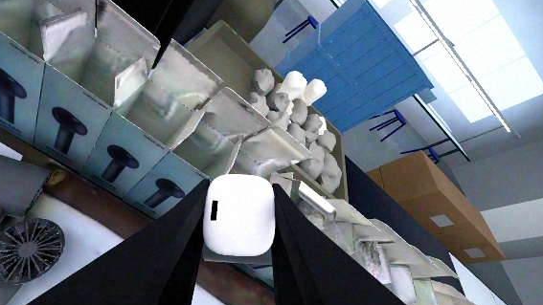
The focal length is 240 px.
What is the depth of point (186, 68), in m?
0.26
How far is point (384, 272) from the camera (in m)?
0.35
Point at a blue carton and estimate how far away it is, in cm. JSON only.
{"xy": [139, 146], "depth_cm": 26.5}
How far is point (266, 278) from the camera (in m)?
0.43
